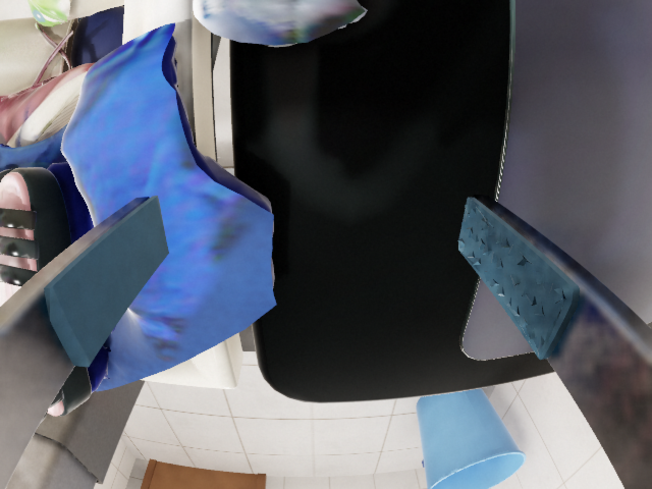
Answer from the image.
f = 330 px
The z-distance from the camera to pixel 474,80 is 15.6 cm.
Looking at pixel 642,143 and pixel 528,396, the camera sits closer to pixel 642,143.
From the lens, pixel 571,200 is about 18.6 cm away.
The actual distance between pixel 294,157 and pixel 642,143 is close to 27.2 cm.
